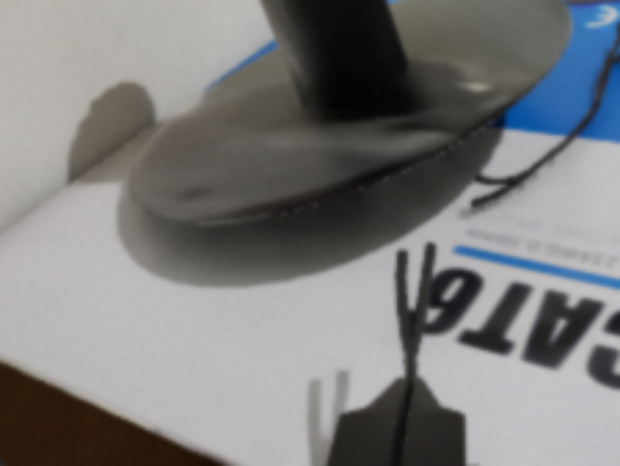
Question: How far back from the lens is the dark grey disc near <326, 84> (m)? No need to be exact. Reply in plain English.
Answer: Approximately 0.37 meters.

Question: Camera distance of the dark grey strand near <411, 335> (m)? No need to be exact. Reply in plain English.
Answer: About 0.22 meters from the camera.

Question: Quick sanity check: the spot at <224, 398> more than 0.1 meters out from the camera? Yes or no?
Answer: yes

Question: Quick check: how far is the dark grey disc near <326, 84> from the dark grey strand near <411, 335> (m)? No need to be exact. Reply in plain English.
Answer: Straight line: 0.18 meters.

